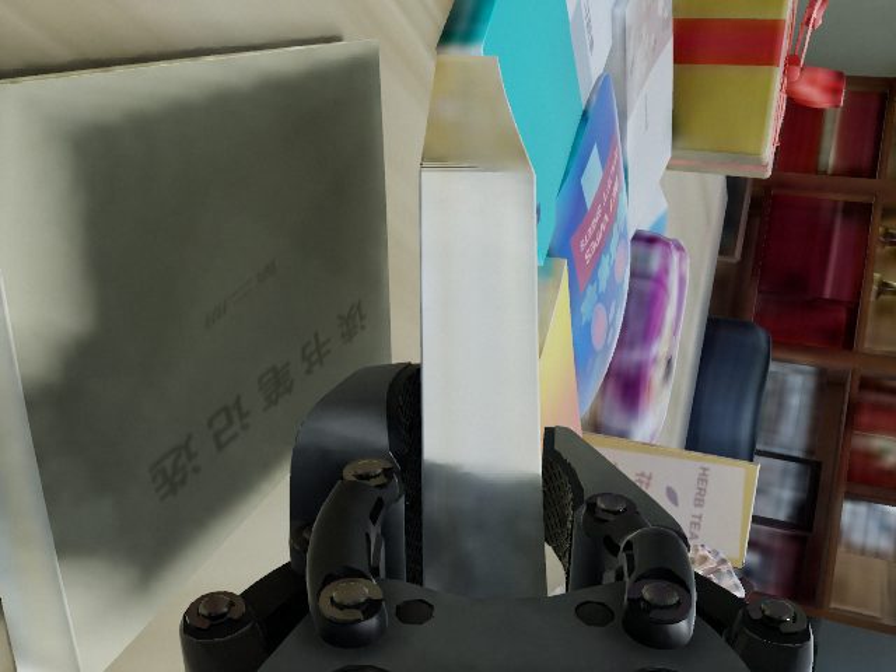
Which direction and how far sideways to align the fingertips with the spot at pixel column 139, row 80? I need it in inches.
Answer: left: 3.1 in
Give the along-axis distance from the fingertip plane to the spot at pixel column 283, row 415. I need it in inches.
Answer: 3.2 in
In the wrist-mounted camera's picture, how far above or below the tool's aim does the spot at pixel column 163, row 207 appear? I need it in inches.
Answer: up: 1.9 in
How far does the arm still need to advance before the fingertips are even with the spot at pixel column 163, row 207? I need it in inches.
Answer: 1.5 in
So is the spot at pixel column 163, row 207 left of the fingers, or right of them?
Answer: left
What vertical offset, in the gripper frame, lies between the spot at pixel column 139, row 80 and the gripper's approach axis? I need it in inches.
Answer: up: 3.1 in
Identify whether the spot at pixel column 283, row 415 is left or right of the gripper in the image.
Answer: left
